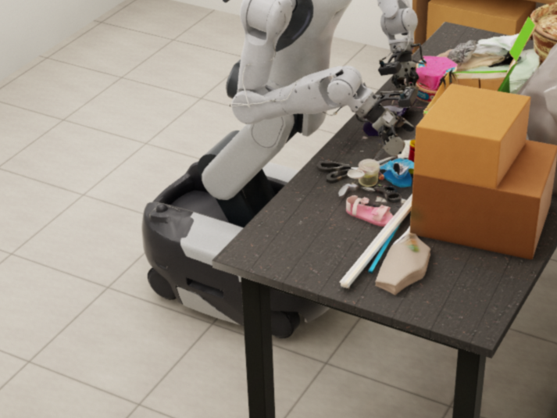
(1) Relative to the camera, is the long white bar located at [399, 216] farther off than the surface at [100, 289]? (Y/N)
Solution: N
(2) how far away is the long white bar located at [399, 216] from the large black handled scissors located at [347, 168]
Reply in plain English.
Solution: The straight-line distance between the large black handled scissors located at [347, 168] and the long white bar located at [399, 216] is 0.3 m.
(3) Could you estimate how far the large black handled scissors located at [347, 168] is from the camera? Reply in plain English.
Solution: The large black handled scissors located at [347, 168] appears at a camera distance of 3.5 m.
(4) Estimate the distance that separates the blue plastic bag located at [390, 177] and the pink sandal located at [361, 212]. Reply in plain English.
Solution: The estimated distance from the pink sandal located at [361, 212] to the blue plastic bag located at [390, 177] is 0.2 m.
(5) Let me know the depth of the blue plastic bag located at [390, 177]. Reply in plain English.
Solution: From the viewpoint of this photo, the blue plastic bag located at [390, 177] is 3.4 m away.
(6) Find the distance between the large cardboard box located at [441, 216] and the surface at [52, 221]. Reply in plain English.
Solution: The estimated distance from the surface at [52, 221] to the large cardboard box located at [441, 216] is 2.0 m.
